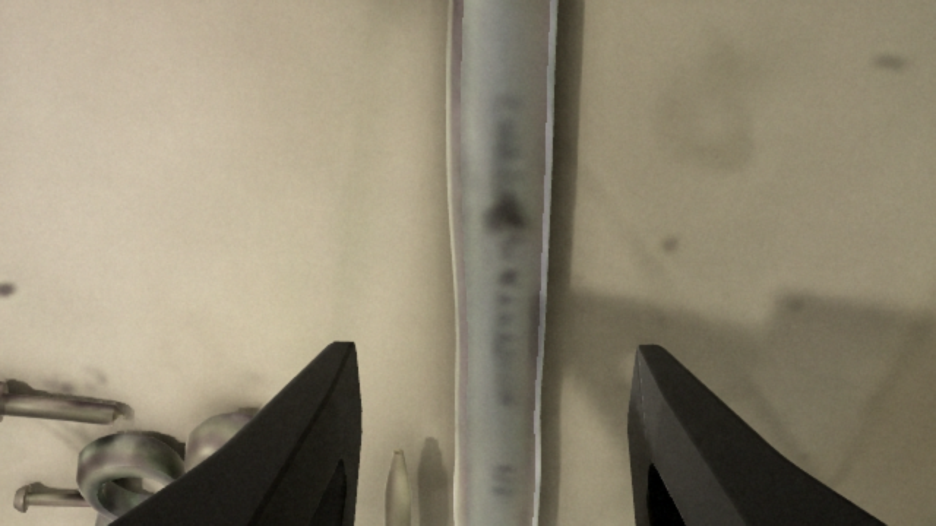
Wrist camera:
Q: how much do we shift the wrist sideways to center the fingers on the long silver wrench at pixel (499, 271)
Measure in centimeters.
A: 0.1 centimetres right
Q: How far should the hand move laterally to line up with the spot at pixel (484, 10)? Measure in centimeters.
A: 0.2 centimetres left
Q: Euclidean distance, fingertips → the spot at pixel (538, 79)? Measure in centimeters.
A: ~4.6 centimetres
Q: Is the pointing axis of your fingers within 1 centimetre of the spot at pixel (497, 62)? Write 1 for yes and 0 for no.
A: 0
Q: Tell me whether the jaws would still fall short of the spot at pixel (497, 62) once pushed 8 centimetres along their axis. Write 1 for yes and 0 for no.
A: 0
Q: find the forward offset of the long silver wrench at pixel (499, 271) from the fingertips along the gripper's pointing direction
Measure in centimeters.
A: ~3.9 centimetres
